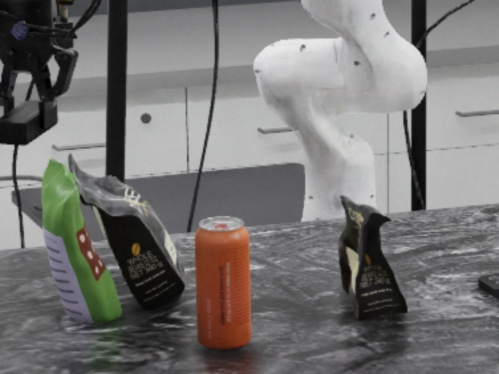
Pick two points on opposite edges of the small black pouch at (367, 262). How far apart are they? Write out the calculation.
Actual span ~ 14.4 cm
Opposite edges: (357, 204), (378, 316)
Span in the image = sqrt((378 - 357)**2 + (316 - 204)**2) = 114 px
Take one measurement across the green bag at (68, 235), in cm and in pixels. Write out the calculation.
Actual span ~ 20.4 cm
Opposite edges: (46, 168), (97, 322)
Span in the image = sqrt((97 - 46)**2 + (322 - 168)**2) = 162 px
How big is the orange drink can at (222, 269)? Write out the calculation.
Actual span ~ 16.6 cm
Opposite edges: (221, 216), (224, 352)
Span in the image = sqrt((224 - 221)**2 + (352 - 216)**2) = 136 px
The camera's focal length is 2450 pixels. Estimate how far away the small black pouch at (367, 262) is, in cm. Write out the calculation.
Distance = focal length * actual span / span in the image = 2450 * 14.4 / 114 = 309.5 cm
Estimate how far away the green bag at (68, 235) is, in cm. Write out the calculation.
Distance = focal length * actual span / span in the image = 2450 * 20.4 / 162 = 308.5 cm
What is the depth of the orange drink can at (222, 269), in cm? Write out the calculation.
Distance = focal length * actual span / span in the image = 2450 * 16.6 / 136 = 299.0 cm
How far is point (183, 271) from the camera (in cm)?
321.4
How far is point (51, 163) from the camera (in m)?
3.095
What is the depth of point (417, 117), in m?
4.071
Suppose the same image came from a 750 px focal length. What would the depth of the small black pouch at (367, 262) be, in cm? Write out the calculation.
Distance = focal length * actual span / span in the image = 750 * 14.4 / 114 = 94.7 cm
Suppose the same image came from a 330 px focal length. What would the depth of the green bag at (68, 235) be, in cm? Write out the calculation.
Distance = focal length * actual span / span in the image = 330 * 20.4 / 162 = 41.6 cm
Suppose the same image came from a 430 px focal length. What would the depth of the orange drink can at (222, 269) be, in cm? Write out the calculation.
Distance = focal length * actual span / span in the image = 430 * 16.6 / 136 = 52.5 cm
